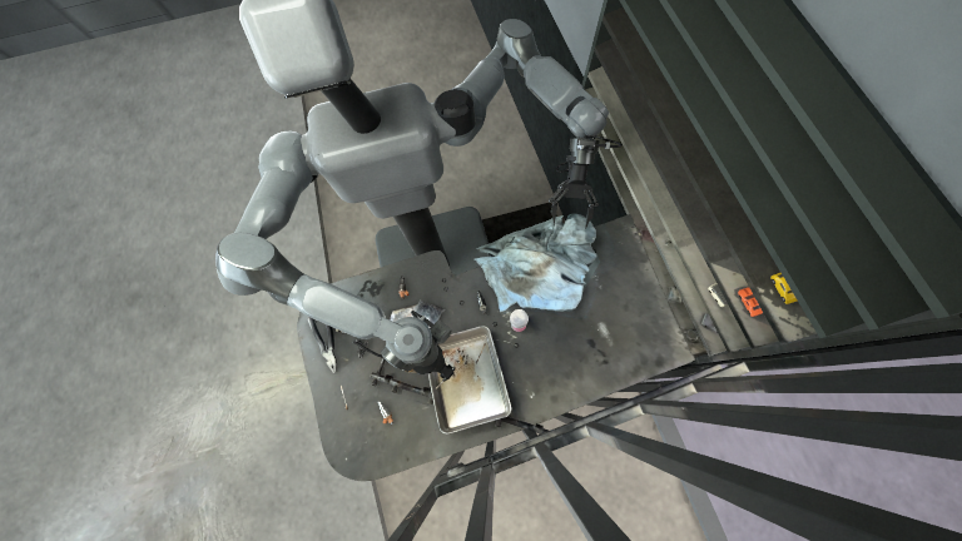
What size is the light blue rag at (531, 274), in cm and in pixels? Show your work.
True size: about 33.9 cm
Edges: (492, 289), (596, 252)
Size in pixels = sqrt((596 - 492)^2 + (289 - 252)^2) = 110 px
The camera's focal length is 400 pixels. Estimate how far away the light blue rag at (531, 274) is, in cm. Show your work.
Depth = focal length * true size / size in pixels = 400 * 33.9 / 110 = 123.3 cm
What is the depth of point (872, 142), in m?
0.60
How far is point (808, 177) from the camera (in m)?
0.70
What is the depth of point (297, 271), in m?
0.80
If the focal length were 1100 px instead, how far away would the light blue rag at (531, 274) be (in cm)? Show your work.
Depth = focal length * true size / size in pixels = 1100 * 33.9 / 110 = 339.0 cm
